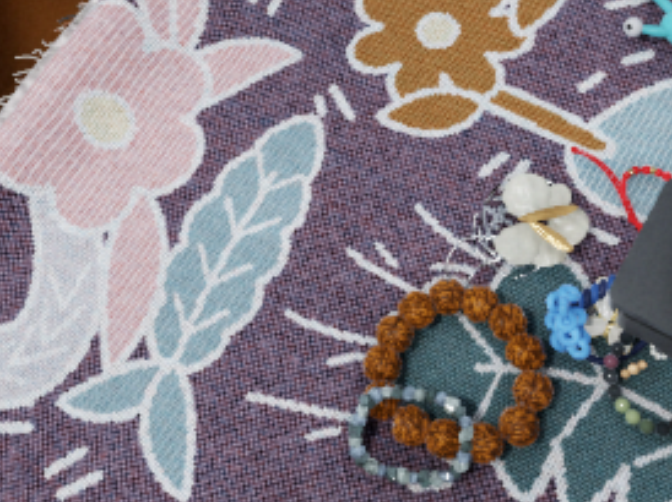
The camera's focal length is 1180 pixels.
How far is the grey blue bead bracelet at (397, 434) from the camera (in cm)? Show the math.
Actual size ≈ 6.4 cm
Endpoints: (348, 426), (472, 447)
Size in pixels = √((472 - 348)² + (447 - 426)²) = 126 px
Depth = focal length · actual size / size in pixels = 1180 · 6.4 / 126 = 59.9 cm
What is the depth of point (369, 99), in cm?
73.7
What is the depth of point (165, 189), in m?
0.730
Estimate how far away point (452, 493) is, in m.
0.606
